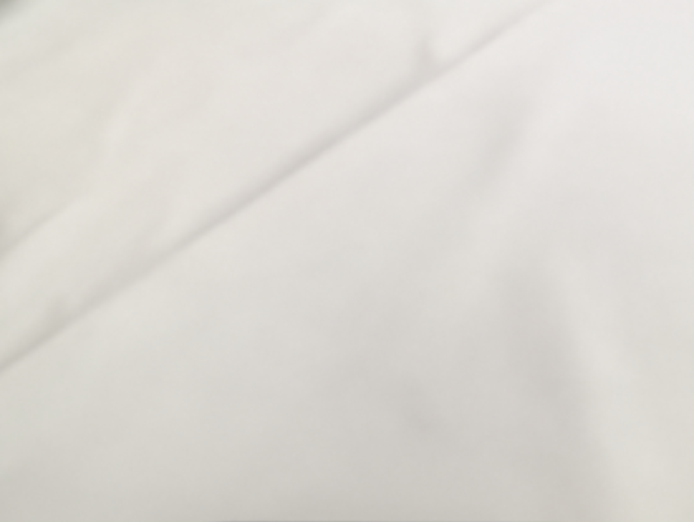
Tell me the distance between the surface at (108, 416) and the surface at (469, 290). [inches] About 4.2 inches.
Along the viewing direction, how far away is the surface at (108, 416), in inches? About 8.6 inches.
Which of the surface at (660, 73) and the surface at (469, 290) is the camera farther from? The surface at (660, 73).
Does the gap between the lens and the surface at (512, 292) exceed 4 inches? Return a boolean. True
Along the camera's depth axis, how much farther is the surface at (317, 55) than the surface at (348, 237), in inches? About 5.0 inches.
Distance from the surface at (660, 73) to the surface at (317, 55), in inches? About 6.5 inches.
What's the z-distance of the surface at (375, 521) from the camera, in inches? About 7.3 inches.
